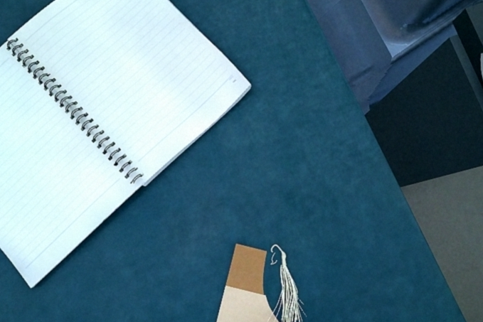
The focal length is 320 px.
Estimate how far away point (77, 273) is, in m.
0.32
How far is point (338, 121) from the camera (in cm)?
32.6
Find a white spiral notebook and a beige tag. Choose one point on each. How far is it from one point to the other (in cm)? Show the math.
White spiral notebook: pixel (70, 109), depth ≈ 32.2 cm
Beige tag: pixel (243, 306), depth ≈ 31.0 cm
Gap in the image plane ≈ 26.2 cm
Depth gap = 32.2 - 31.0 = 1.2 cm
Straight-line distance = √(gap in the image plane² + depth gap²) = √(26.2² + 1.2²) = 26.2 cm
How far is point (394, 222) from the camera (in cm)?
31.6
